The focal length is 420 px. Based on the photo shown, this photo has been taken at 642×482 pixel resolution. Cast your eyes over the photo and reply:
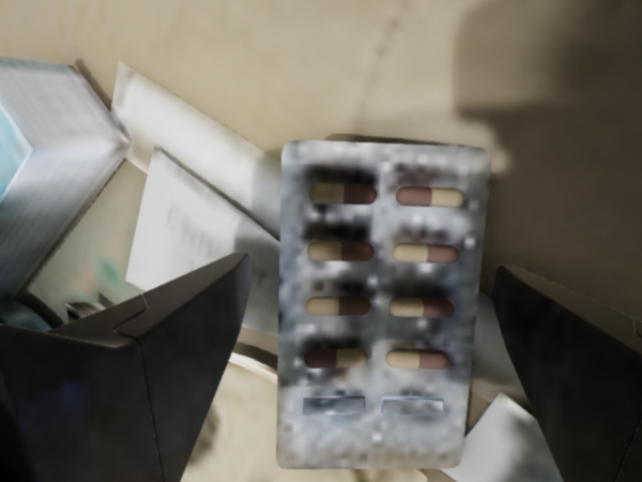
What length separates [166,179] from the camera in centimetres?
16.0

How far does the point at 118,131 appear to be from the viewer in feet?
0.546

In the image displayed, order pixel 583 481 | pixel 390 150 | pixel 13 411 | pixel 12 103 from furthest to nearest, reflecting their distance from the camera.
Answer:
pixel 12 103
pixel 390 150
pixel 583 481
pixel 13 411

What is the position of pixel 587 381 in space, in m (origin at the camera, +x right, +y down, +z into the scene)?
(0.046, 0.024, 0.073)

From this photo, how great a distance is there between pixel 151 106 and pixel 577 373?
157 millimetres

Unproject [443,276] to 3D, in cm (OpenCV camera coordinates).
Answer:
(3.7, 1.1, 12.5)

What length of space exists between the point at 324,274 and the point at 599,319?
69 mm

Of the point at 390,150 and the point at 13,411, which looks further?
the point at 390,150

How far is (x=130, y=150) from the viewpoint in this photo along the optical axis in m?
0.169

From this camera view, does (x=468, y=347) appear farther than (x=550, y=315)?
Yes

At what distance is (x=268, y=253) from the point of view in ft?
0.470

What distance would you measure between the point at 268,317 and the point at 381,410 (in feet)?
0.158

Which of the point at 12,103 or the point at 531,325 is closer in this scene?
the point at 531,325

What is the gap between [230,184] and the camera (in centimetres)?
15.3

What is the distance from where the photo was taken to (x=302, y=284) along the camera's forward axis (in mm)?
123

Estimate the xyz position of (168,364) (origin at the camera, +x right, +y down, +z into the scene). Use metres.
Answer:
(-0.026, 0.021, 0.071)

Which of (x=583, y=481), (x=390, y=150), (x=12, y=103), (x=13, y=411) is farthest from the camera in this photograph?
(x=12, y=103)

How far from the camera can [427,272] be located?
0.411ft

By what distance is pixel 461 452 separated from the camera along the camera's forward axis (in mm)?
135

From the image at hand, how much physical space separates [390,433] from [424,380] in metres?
0.020

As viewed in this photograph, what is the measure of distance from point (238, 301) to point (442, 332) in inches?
2.54

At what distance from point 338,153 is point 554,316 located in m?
0.066

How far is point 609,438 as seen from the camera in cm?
6.8
